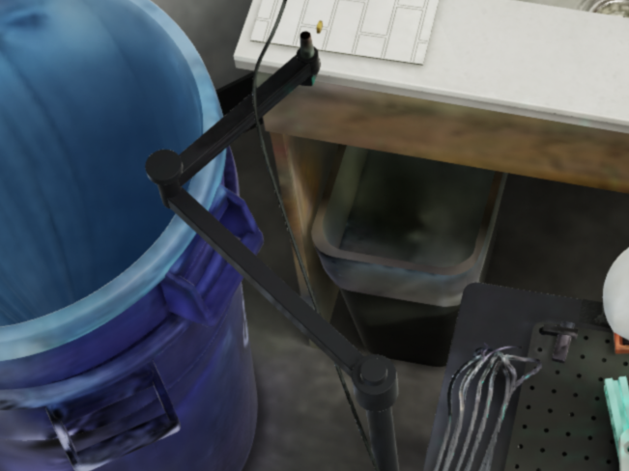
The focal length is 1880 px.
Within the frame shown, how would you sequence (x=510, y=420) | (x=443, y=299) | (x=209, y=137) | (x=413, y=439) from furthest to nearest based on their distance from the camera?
(x=413, y=439)
(x=443, y=299)
(x=510, y=420)
(x=209, y=137)

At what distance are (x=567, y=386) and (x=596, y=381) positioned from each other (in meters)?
0.03

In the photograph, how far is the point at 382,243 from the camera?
288.1cm

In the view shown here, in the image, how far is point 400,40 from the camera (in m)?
2.31

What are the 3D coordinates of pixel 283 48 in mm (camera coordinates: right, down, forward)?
(-38, -232, 2326)

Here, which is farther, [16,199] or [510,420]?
[16,199]

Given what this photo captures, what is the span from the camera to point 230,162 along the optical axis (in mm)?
2457

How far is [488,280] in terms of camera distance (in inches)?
123.41

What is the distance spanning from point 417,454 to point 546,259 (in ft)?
1.35

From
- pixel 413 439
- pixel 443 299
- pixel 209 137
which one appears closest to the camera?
pixel 209 137

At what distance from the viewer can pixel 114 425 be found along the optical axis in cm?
247.9

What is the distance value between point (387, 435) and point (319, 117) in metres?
0.64

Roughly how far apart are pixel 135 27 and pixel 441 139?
0.43 meters

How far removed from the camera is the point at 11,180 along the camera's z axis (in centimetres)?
278.1

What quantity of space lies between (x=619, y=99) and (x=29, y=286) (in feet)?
3.43

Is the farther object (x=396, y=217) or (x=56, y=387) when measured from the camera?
(x=396, y=217)

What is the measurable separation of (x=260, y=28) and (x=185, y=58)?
11.0cm

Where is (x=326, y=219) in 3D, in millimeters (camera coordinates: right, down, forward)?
(17, -24, 2797)

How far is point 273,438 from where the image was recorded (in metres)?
3.02

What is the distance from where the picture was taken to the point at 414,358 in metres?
3.05

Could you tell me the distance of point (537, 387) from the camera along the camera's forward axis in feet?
7.21

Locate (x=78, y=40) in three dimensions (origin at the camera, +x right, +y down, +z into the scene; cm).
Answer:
(-32.0, -26.5, 254.7)

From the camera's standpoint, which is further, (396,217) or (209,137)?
(396,217)
